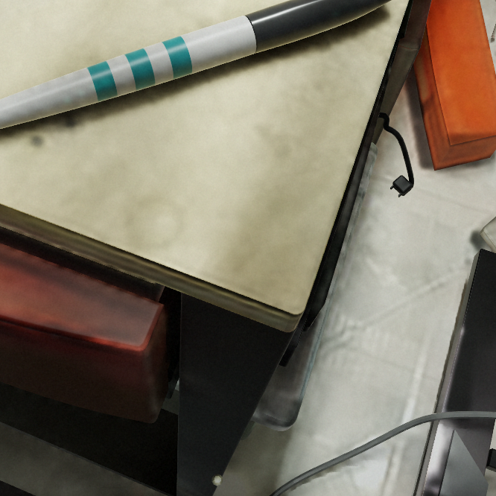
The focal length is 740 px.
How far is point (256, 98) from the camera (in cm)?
23.1
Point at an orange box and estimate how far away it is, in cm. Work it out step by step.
Location: (443, 55)
Opposite edges: (416, 84), (494, 66)
Size in the image = √((494 - 416)² + (84 - 66)²) = 80 px
True size ≈ 13.1 cm
Distance = focal length × true size / size in the image = 740 × 13.1 / 80 = 121.2 cm
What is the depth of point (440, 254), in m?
1.194
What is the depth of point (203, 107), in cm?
23.0
